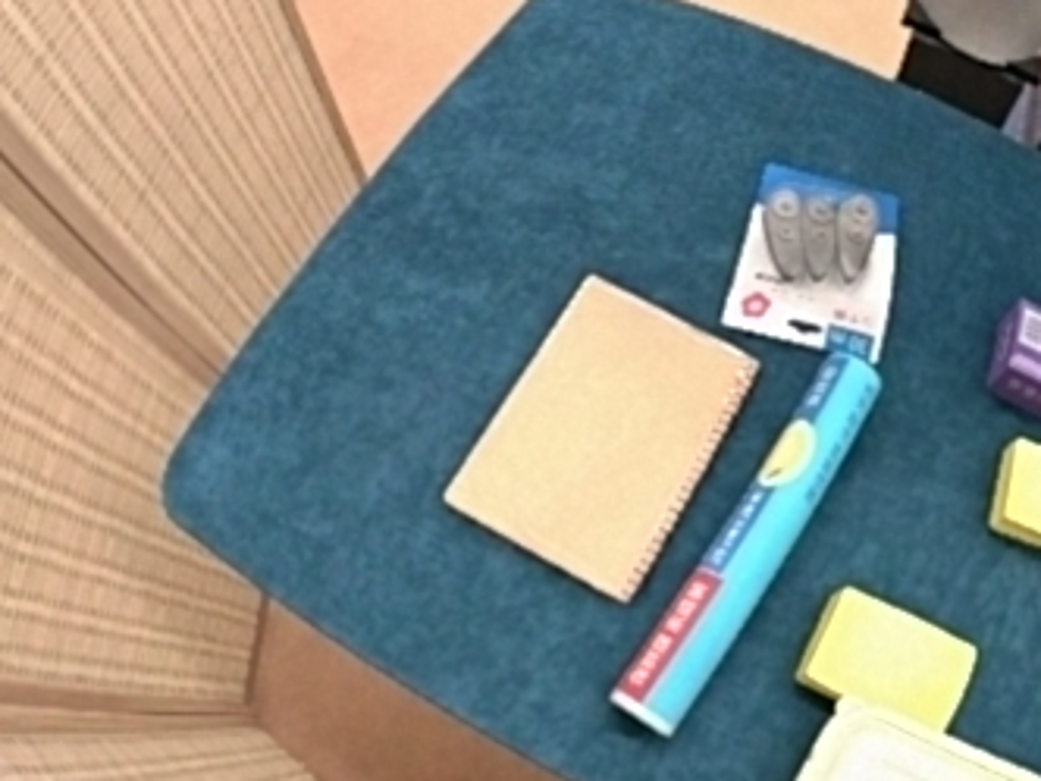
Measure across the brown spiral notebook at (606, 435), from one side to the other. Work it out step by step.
True size ~ 15.5 cm
Opposite edges: (517, 386), (702, 488)
Size in pixels = sqrt((702 - 517)**2 + (488 - 386)**2) = 211 px
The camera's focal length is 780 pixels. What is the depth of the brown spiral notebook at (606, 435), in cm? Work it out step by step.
Distance = focal length * true size / size in pixels = 780 * 15.5 / 211 = 57.3 cm
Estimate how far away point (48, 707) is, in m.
0.714
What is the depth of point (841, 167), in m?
0.638
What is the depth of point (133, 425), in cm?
87.6
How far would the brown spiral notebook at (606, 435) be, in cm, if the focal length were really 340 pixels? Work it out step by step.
Distance = focal length * true size / size in pixels = 340 * 15.5 / 211 = 25.0 cm
